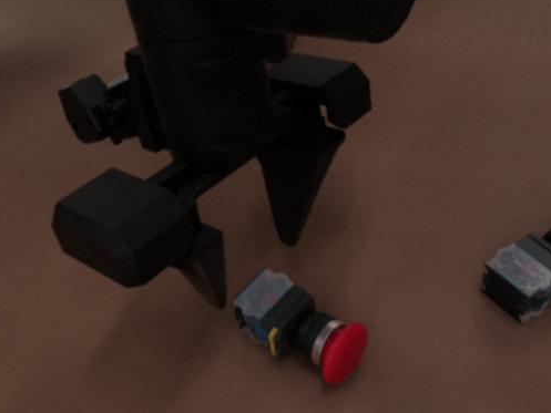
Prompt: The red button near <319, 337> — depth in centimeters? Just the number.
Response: 36.5

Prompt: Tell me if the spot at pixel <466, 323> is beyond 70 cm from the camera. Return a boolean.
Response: False

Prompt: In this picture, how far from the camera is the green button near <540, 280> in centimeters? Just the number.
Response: 38.0

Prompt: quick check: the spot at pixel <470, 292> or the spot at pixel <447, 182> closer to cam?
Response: spot at pixel <470, 292>

